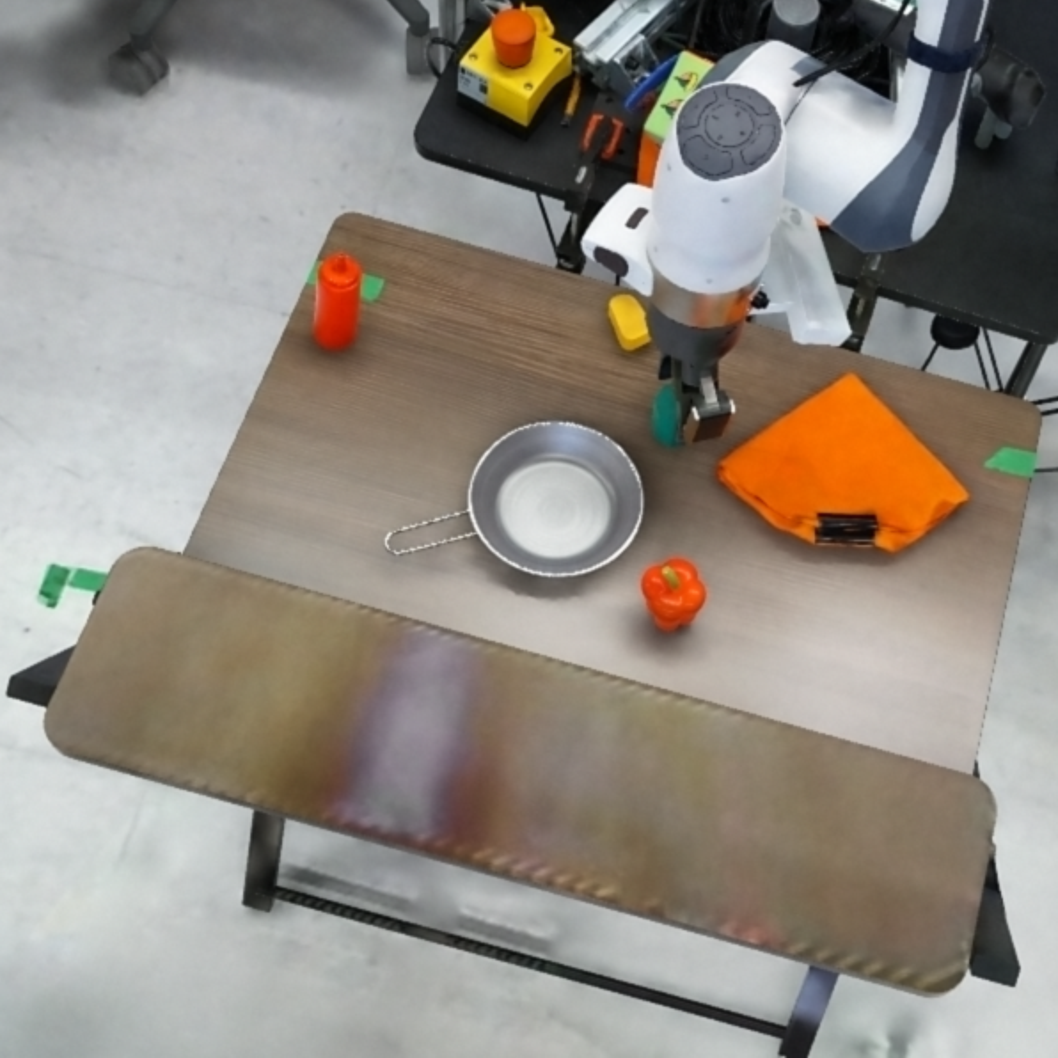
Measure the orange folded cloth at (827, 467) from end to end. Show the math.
Physical size ≈ 14.9 cm
Edge pixels: (780, 419), (903, 546)
Size in the image = √((903 − 780)² + (546 − 419)²) = 177 px
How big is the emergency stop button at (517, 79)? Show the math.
Physical size ≈ 9.5 cm
Edge pixels: (469, 40), (553, 109)
Size in the image = √((553 − 469)² + (109 − 40)²) = 109 px
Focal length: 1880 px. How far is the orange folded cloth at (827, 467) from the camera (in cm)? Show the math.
Depth = focal length × physical size ÷ size in the image = 1880 × 14.9 ÷ 177 = 158.3 cm
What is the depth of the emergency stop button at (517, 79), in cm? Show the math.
Depth = focal length × physical size ÷ size in the image = 1880 × 9.5 ÷ 109 = 163.9 cm
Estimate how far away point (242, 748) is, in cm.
123.9
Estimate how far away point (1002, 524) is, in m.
1.546
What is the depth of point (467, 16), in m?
1.724
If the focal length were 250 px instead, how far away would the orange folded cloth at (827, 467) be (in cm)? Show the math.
Depth = focal length × physical size ÷ size in the image = 250 × 14.9 ÷ 177 = 21.0 cm
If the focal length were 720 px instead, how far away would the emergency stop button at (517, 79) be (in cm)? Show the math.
Depth = focal length × physical size ÷ size in the image = 720 × 9.5 ÷ 109 = 62.8 cm
